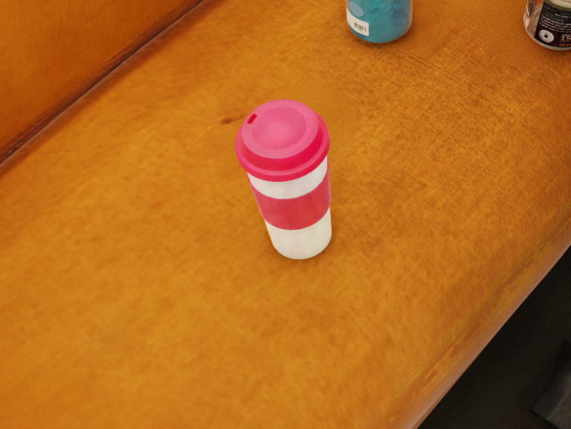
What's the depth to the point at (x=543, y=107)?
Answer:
1.34 metres
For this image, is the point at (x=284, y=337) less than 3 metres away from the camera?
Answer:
yes
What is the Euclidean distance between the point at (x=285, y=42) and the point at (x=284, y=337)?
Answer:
0.43 metres
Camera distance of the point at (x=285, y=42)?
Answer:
1.42 metres
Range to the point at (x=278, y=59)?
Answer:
1.41 metres
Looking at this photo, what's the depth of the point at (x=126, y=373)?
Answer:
1.16 metres
